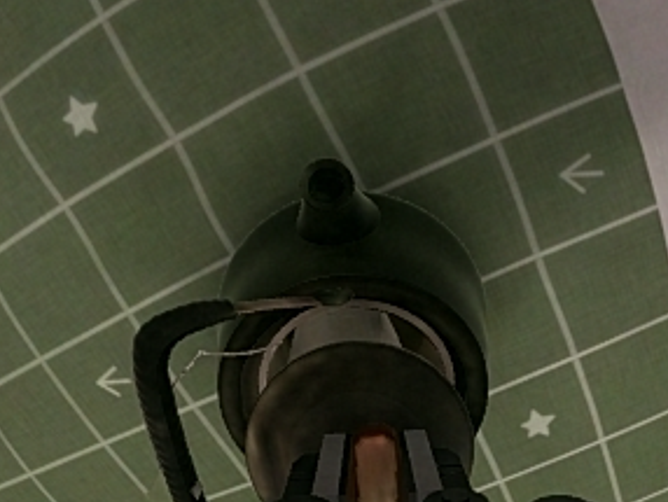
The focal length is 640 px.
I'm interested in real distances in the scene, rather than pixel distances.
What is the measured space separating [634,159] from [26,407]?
0.264 metres

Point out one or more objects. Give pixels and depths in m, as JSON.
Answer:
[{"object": "black kettle", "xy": [332, 258], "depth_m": 0.170}]

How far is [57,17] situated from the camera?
197 mm

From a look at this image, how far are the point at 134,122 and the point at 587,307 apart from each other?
17.7cm

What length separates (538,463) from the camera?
0.256m

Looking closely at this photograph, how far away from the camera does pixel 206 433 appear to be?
255 mm

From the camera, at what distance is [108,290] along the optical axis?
9.16 inches

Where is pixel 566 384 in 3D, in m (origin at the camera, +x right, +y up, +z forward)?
(0.093, -0.052, 0.241)

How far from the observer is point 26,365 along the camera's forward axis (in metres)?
0.246

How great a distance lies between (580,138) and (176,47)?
5.43 inches

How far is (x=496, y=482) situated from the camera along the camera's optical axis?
0.260 m

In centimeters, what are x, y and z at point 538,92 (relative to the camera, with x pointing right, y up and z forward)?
(6.7, 5.4, 20.2)

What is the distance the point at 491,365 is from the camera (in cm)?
23.9

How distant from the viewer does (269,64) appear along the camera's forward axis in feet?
0.665

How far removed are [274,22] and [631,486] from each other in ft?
0.812
